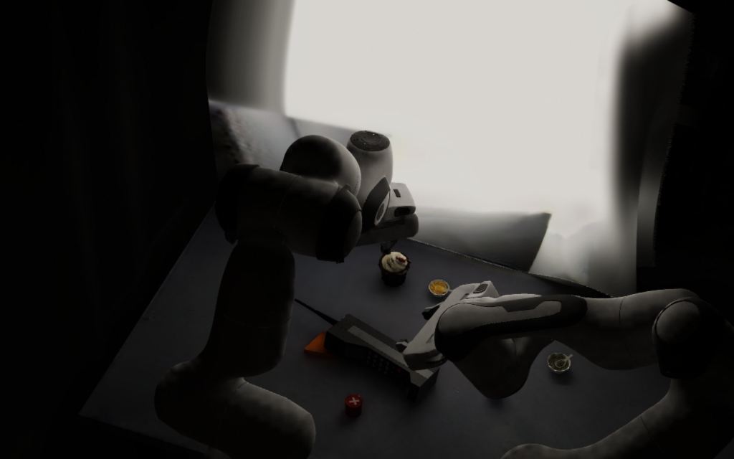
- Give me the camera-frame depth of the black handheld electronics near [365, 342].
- 2.69 metres
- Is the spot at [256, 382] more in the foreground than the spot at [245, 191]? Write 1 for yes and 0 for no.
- 0
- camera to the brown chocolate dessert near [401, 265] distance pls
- 2.81 metres
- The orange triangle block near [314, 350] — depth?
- 2.72 metres
